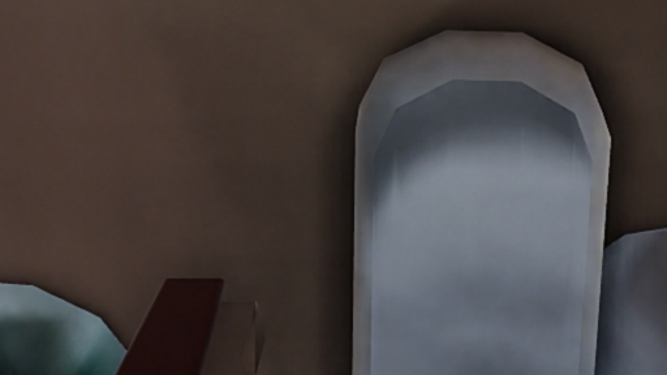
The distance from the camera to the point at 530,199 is 110 millimeters.
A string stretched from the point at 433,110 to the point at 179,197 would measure 25 millimeters.
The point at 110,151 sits 120 millimeters from the camera.
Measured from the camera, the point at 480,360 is 116 millimeters away.
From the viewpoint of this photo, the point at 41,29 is 117 millimeters away.
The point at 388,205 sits 111 millimeters from the camera.
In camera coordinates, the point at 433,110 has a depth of 108 millimeters.
